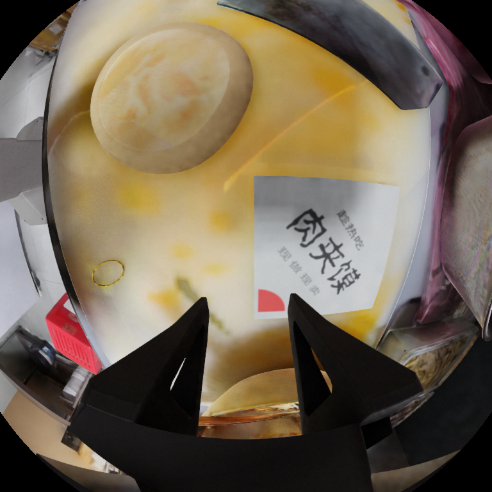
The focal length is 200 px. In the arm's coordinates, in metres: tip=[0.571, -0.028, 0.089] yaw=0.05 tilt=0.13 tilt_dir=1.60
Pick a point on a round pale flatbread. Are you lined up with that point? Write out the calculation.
Round pale flatbread: at (143, 104)
Spot straight below the gripper: (247, 262)
Gap right in the picture ≈ -0.062 m
Gap up in the picture ≈ 0.115 m
Picture right, in the arm's axes = (cos(yaw), sin(yaw)) = (cos(0.05), sin(0.05)) = (0.999, 0.050)
Picture up, in the arm's axes = (-sin(yaw), cos(yaw)) = (-0.050, 0.999)
Move = gap right · picture right + gap up · picture up = -0.062 · (0.999, 0.050) + 0.115 · (-0.050, 0.999) = (-0.068, 0.112) m
Target = tip + move = (0.571, -0.028) + (-0.068, 0.112) = (0.503, 0.084) m
Length of the move = √((-0.068)² + 0.112²) = 0.131 m
Lined up (within 0.02 m)? 0.131 ≥ 0.02, so no
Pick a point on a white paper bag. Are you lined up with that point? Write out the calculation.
White paper bag: at (339, 270)
Spot straight below the gripper: (247, 262)
Gap right in the picture ≈ 0.078 m
Gap up in the picture ≈ -0.008 m
Picture right, in the arm's axes = (cos(yaw), sin(yaw)) = (cos(0.05), sin(0.05)) = (0.999, 0.050)
Picture up, in the arm's axes = (-sin(yaw), cos(yaw)) = (-0.050, 0.999)
Move = gap right · picture right + gap up · picture up = 0.078 · (0.999, 0.050) + (-0.008) · (-0.050, 0.999) = (0.078, -0.004) m
Target = tip + move = (0.571, -0.028) + (0.078, -0.004) = (0.649, -0.032) m
Length of the move = √(0.078² + (-0.004)²) = 0.078 m
Lined up (within 0.02 m)? 0.078 ≥ 0.02, so no
